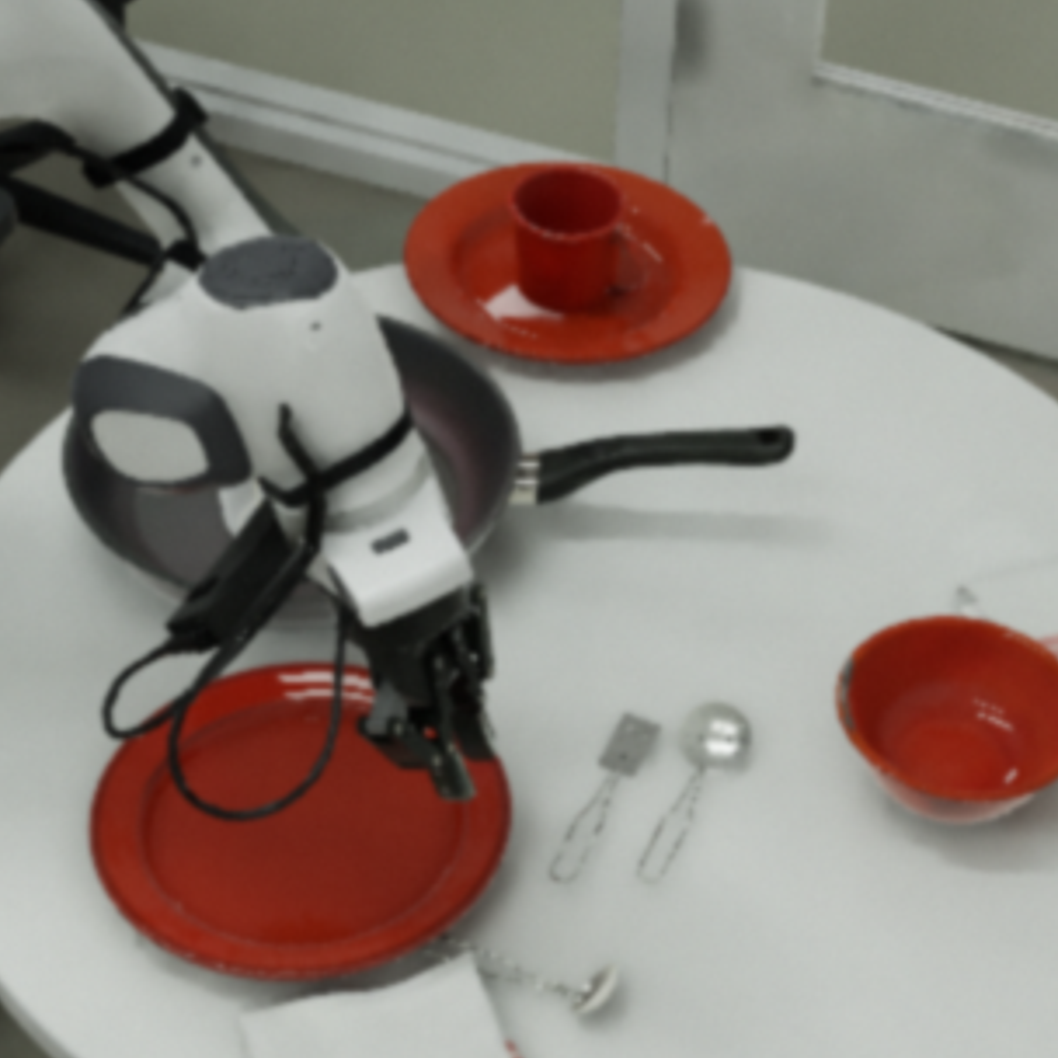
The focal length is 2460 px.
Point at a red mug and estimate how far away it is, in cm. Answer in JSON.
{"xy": [551, 203], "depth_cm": 194.5}
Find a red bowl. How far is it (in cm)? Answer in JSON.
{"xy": [920, 694], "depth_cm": 168.0}
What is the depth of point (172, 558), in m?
1.702
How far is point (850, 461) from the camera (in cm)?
185.8
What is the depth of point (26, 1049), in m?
2.284
